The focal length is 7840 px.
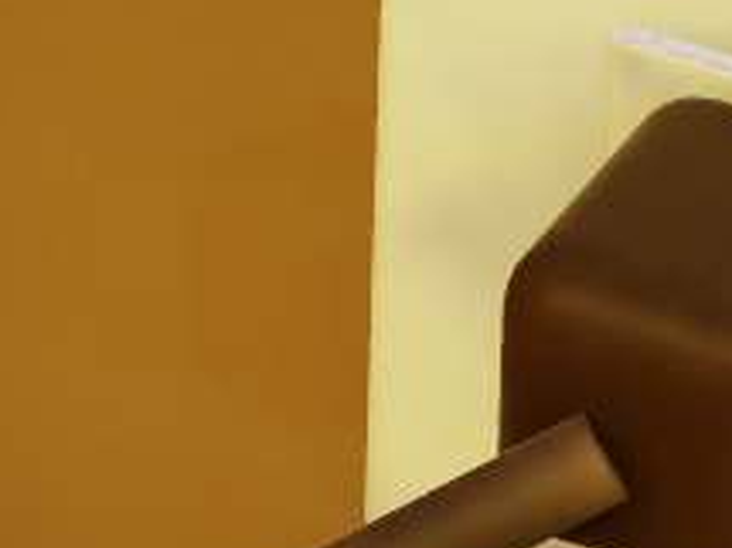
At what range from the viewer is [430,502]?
0.536 metres

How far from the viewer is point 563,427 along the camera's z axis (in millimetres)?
535

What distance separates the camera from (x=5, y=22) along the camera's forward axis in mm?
592

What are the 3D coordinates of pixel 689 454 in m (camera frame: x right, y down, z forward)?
(0.022, 0.012, 0.534)

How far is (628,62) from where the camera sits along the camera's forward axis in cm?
55.7

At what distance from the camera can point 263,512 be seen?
60.5 centimetres

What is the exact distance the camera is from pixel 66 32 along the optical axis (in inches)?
23.20

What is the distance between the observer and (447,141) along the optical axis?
1.872 feet

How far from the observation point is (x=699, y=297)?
531 millimetres

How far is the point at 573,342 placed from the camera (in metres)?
0.534
